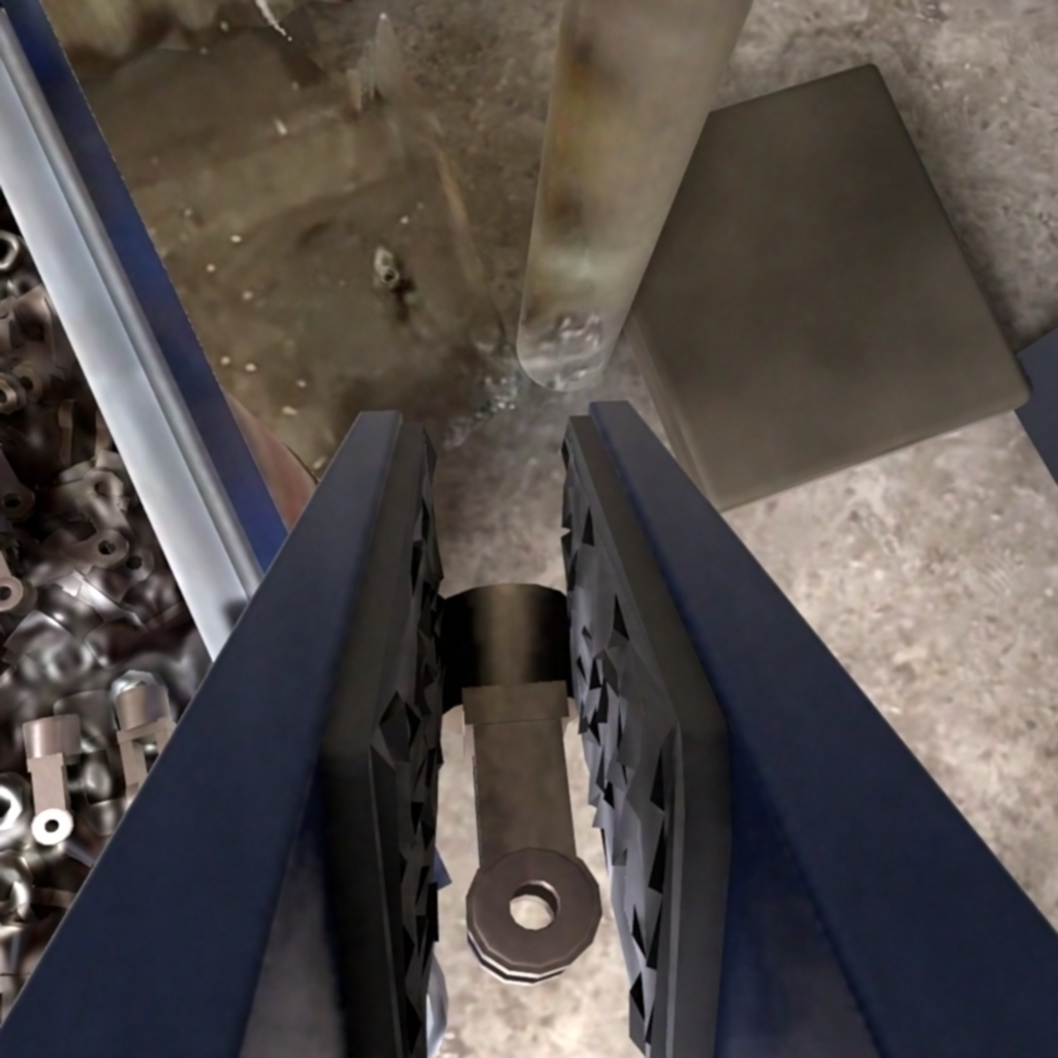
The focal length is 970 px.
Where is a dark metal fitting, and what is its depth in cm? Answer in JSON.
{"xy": [527, 819], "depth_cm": 7.9}
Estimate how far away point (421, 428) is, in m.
0.08
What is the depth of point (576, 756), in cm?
85.3
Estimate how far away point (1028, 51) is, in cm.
101.8
